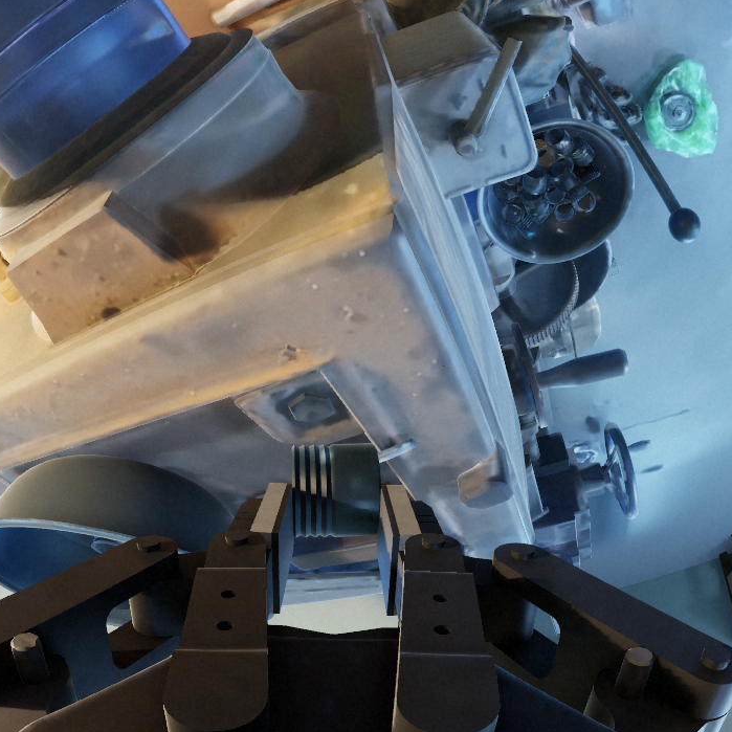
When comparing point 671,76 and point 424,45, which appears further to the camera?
point 671,76

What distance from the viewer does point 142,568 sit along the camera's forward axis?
0.092m

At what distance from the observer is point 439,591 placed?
8.2 cm

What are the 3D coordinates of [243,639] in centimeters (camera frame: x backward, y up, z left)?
(-6.6, -3.8, 1.6)

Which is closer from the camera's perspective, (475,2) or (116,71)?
(116,71)

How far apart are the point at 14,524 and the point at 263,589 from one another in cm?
19.9

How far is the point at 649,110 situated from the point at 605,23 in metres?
0.266

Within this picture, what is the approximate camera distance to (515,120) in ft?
1.090

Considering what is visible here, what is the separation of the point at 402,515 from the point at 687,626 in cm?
7.2

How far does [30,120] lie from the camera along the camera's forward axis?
7.25 inches

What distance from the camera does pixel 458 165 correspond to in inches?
14.11

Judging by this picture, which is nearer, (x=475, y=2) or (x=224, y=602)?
(x=224, y=602)

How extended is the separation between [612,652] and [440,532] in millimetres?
58

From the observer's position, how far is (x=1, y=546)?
0.924 feet

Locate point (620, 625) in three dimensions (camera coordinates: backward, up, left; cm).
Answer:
(-7.6, -4.3, -4.4)

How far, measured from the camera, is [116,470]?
10.04 inches

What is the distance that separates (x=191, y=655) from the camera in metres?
0.058

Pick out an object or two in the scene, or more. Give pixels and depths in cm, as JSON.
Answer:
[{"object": "steel sleeve", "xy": [325, 472], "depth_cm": 14.9}]
